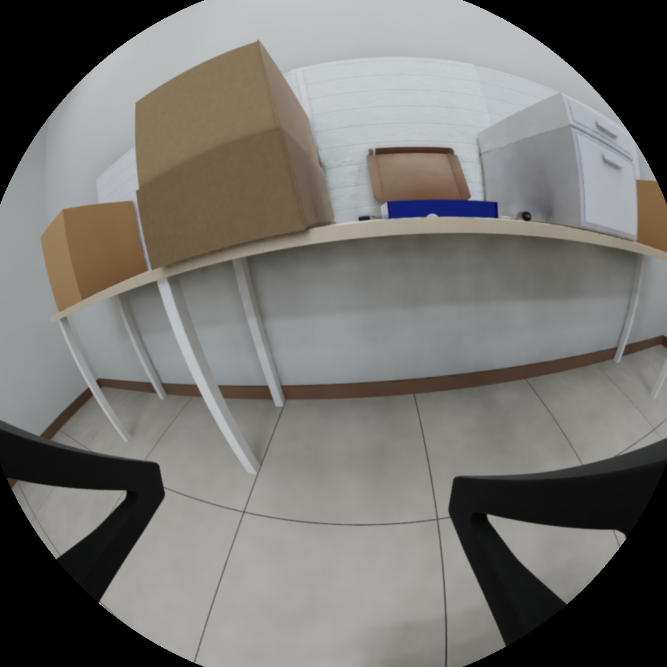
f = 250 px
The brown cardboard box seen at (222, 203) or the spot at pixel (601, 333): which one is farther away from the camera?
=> The spot at pixel (601, 333)
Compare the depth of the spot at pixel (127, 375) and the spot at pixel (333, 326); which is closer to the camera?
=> The spot at pixel (333, 326)
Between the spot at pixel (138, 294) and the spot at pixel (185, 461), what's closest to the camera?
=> The spot at pixel (185, 461)
